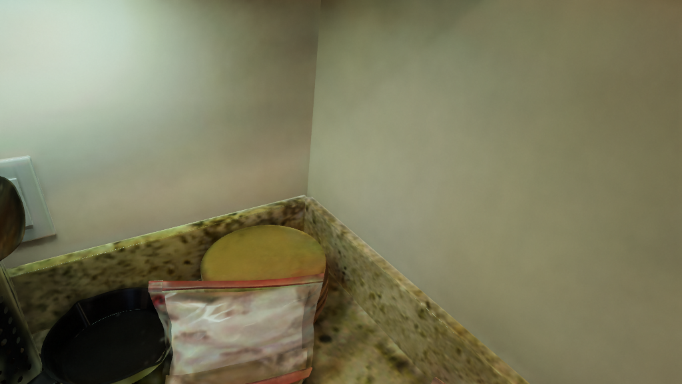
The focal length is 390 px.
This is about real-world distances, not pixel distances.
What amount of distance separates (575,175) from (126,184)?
529mm

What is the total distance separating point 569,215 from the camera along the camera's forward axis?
1.125 ft

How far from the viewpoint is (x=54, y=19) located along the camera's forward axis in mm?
412

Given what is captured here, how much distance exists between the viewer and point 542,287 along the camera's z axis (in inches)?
14.86

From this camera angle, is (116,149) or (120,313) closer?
(116,149)

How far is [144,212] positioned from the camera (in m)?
0.562

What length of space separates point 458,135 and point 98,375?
514 mm

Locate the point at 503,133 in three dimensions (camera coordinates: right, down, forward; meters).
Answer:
(0.158, -0.057, 0.379)

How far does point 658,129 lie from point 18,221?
0.558 metres

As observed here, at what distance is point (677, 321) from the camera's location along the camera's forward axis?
0.293 m

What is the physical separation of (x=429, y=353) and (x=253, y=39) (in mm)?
485

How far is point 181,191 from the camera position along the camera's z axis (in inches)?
22.87

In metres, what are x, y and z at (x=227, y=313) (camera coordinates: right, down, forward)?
(-0.135, 0.144, 0.463)

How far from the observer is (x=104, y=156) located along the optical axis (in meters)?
0.499

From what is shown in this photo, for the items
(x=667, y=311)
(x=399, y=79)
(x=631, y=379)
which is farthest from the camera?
(x=399, y=79)

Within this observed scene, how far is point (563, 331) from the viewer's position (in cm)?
36.9

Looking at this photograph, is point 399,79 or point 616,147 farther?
point 399,79

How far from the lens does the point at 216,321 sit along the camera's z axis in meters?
0.455

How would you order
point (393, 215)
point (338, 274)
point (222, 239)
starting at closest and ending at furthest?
point (393, 215) < point (222, 239) < point (338, 274)

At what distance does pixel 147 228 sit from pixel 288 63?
323 millimetres

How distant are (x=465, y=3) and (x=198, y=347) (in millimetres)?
463

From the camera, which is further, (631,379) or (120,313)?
(120,313)

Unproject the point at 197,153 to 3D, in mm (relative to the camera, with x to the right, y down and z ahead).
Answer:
(-210, -56, 570)
